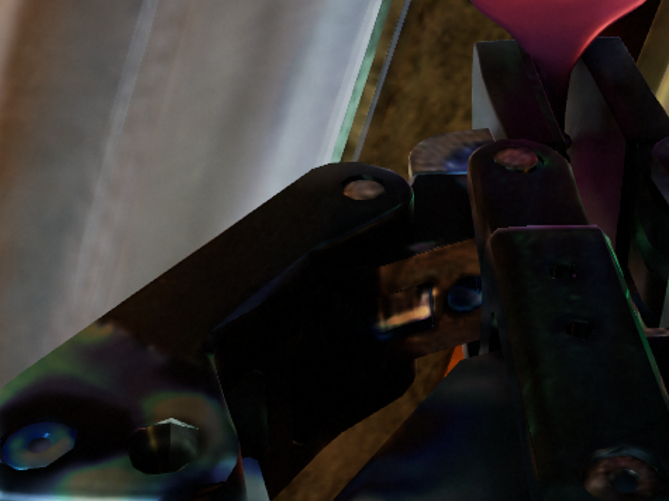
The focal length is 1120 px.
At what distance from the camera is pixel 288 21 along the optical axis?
0.523 metres

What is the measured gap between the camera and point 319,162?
50.4 cm

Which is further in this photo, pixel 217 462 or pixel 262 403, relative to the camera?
pixel 262 403

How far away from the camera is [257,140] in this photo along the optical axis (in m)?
0.534

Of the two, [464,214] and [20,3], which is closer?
[464,214]

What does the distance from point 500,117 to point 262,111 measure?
0.395m

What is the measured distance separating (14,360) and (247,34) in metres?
0.269

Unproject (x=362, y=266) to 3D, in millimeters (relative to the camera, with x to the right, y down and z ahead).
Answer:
(3, 2, 122)

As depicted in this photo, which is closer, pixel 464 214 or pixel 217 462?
pixel 217 462

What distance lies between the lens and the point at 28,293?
2.246 ft

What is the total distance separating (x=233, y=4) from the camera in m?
0.578

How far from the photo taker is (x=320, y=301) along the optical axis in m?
0.136

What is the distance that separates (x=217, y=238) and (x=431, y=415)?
0.032 m

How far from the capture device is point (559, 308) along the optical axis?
0.096 meters

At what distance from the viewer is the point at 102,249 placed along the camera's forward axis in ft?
2.229

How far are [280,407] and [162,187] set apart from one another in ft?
1.706

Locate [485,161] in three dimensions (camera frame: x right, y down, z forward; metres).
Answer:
(0.018, -0.010, 0.129)

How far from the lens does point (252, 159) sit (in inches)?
21.05

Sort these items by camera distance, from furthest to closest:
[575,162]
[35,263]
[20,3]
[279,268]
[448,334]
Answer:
[35,263] > [20,3] > [575,162] > [448,334] > [279,268]

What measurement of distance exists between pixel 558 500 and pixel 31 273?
63.6 cm

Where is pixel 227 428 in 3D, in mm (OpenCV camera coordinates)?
(-9, 14, 91)

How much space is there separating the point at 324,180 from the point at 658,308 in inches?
1.79

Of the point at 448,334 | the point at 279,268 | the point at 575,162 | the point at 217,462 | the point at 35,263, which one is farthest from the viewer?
the point at 35,263
